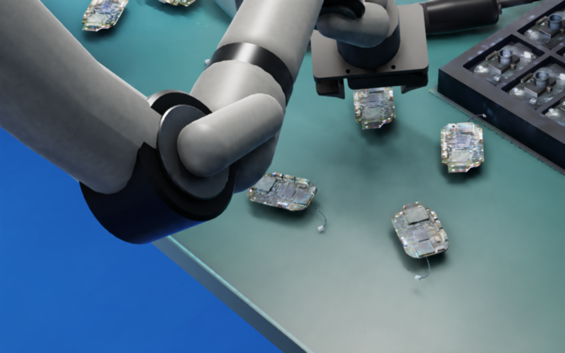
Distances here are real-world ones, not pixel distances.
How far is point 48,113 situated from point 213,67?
18.2cm

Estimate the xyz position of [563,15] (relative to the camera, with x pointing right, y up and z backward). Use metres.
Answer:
(0.282, 0.162, -1.453)

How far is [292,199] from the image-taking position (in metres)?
1.31

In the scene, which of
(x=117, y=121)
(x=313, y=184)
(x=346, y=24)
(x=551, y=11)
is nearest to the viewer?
(x=117, y=121)

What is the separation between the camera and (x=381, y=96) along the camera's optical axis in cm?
140.6

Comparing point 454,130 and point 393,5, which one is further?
point 454,130

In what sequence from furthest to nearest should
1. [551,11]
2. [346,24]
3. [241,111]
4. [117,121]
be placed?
1. [551,11]
2. [346,24]
3. [241,111]
4. [117,121]

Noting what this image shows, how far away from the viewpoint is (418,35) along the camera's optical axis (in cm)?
127.8

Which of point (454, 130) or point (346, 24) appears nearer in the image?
point (346, 24)

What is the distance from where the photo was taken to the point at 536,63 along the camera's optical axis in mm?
1394

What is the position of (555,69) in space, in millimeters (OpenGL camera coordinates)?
(263, 103, -1391)

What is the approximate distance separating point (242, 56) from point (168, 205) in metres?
0.16

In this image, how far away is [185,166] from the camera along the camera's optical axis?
90.2cm

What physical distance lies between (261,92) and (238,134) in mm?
78

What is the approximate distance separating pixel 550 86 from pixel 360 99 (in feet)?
0.60

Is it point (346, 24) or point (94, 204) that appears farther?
point (346, 24)

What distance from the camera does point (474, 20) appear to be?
1.47 metres

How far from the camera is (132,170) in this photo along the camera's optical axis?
35.00 inches

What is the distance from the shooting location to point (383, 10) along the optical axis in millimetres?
1219

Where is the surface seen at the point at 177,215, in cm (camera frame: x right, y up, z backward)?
(-6.5, -2.4, -89.8)

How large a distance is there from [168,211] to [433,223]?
425mm

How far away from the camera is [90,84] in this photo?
0.86 metres

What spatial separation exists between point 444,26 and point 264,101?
0.55 meters
